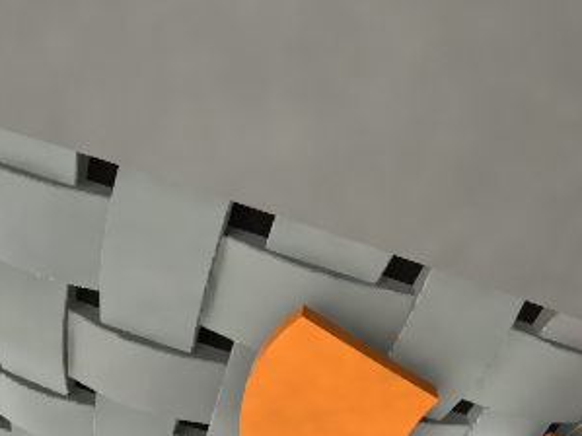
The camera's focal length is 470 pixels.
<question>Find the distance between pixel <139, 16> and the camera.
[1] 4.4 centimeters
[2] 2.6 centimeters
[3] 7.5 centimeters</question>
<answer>[3]</answer>
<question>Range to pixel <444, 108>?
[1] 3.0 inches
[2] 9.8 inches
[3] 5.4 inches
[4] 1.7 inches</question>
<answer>[1]</answer>
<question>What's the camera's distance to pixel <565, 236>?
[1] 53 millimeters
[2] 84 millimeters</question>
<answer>[2]</answer>
